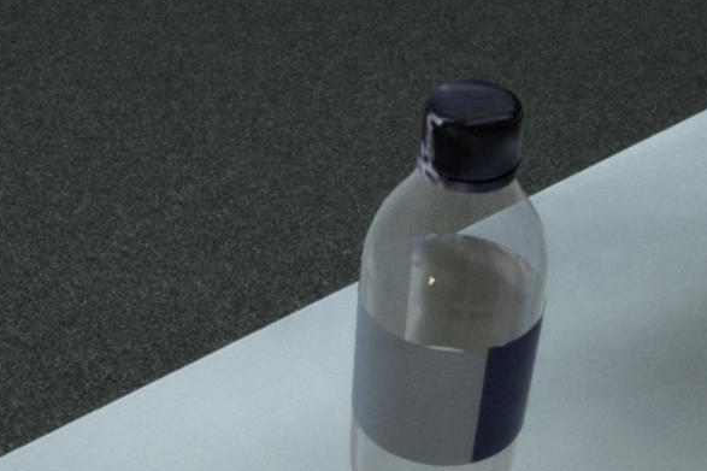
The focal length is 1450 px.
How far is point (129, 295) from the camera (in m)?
2.109
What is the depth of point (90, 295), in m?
2.104
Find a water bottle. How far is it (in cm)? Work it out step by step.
Location: (454, 380)
Edge pixels: (351, 396), (524, 416)
Apparent size = sqrt((524 - 351)^2 + (416 - 396)^2) = 174 px
Actual size: about 5.9 cm
Depth = focal length * actual size / apparent size = 1450 * 5.9 / 174 = 49.2 cm
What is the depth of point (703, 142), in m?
0.837
